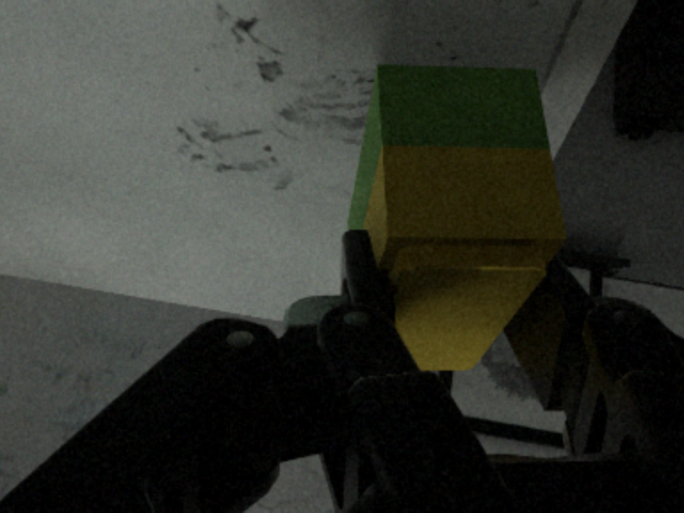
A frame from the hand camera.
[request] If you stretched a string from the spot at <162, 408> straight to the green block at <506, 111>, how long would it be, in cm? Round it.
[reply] 9
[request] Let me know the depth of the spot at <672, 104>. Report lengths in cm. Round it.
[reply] 143
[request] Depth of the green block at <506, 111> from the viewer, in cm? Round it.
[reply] 14
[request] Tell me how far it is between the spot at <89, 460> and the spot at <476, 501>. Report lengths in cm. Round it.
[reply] 4
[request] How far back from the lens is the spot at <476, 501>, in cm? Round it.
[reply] 8
